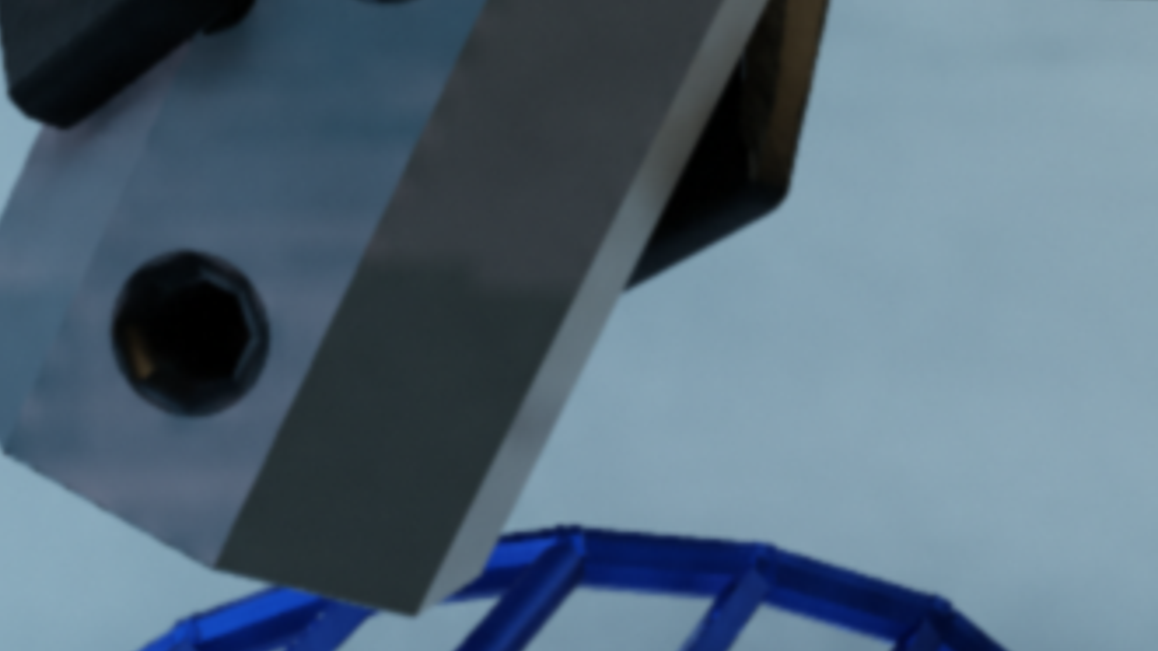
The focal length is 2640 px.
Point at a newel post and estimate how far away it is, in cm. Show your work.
Position in the image: (337, 327)
Edges: (136, 78), (608, 314)
Size in pixels = sqrt((608 - 136)**2 + (314 - 78)**2) = 528 px
Actual size ~ 3.5 cm
Distance from the camera = focal length * actual size / size in pixels = 2640 * 3.5 / 528 = 17.5 cm
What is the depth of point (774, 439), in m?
0.424
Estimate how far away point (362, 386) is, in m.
0.168
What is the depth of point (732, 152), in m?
0.188
